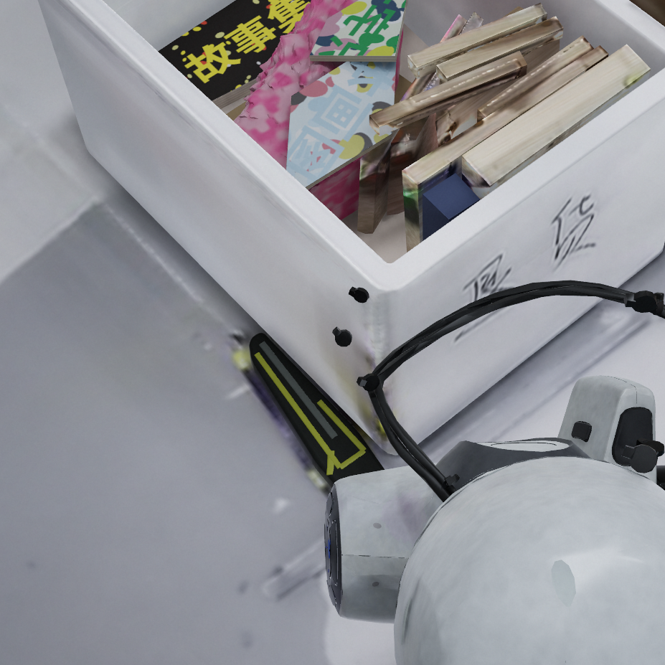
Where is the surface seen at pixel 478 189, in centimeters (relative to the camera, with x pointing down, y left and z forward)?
(-9.0, -9.2, 98.4)

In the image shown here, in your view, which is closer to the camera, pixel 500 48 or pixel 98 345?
pixel 500 48

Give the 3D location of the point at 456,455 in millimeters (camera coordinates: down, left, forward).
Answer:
(61, -61, 767)

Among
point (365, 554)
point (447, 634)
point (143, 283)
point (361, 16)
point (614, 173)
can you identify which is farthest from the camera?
point (143, 283)

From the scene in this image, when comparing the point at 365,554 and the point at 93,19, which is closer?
the point at 365,554

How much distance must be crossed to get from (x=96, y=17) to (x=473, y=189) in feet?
0.925

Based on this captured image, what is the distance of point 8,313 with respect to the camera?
1178 millimetres

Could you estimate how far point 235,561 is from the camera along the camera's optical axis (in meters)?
1.057

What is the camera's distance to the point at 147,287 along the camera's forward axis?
1.183 metres

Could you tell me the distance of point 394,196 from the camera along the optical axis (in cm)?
111.4

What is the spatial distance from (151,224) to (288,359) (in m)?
0.176

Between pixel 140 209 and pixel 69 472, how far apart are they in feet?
0.765

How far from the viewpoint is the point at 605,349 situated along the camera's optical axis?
1.130m

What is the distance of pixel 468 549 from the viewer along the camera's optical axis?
423 millimetres

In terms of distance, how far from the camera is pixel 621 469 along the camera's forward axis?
480 millimetres

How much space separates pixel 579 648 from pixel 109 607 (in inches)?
27.26

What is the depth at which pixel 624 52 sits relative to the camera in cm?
101.5
